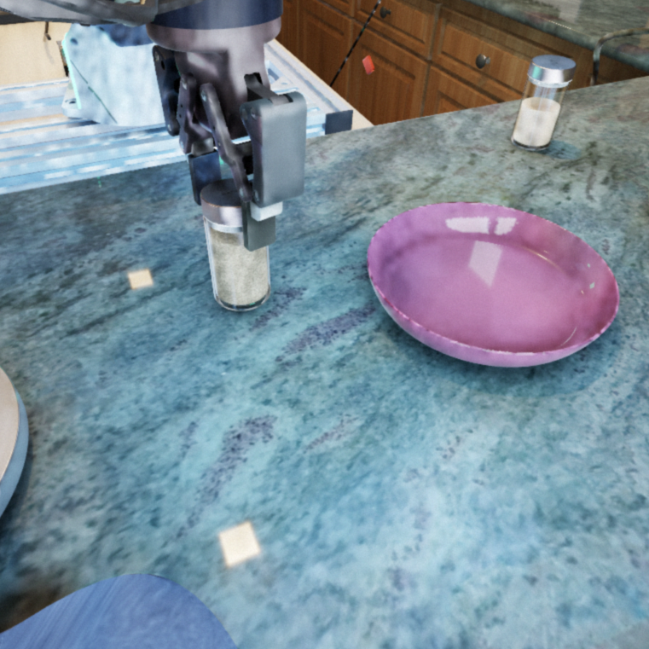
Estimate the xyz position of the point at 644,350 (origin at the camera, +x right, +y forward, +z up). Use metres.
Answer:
(0.226, 0.396, -0.018)

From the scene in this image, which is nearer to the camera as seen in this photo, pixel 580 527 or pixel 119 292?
pixel 580 527

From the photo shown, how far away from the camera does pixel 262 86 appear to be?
0.283 m

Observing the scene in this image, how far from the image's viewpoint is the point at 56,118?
66.1 cm

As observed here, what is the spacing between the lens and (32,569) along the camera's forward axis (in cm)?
27.1

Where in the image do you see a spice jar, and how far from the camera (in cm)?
[547, 111], 58.4 cm

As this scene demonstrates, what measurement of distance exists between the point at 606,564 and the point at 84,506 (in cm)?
27.3

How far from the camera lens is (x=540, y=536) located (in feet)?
0.967

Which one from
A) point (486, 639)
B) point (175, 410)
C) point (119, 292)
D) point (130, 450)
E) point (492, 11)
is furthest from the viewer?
point (492, 11)

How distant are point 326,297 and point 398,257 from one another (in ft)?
0.261

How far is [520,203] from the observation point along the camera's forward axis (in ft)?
1.760

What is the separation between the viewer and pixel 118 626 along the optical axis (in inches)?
9.99

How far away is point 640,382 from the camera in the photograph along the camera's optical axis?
374 millimetres

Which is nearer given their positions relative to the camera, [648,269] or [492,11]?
[648,269]

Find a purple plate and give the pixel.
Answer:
[522, 317]

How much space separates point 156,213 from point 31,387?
21.4 cm

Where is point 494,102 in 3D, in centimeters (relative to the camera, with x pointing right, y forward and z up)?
(39.9, 127.8, 52.4)

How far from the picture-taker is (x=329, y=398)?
0.354 meters

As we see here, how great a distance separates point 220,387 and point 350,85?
1.763 meters
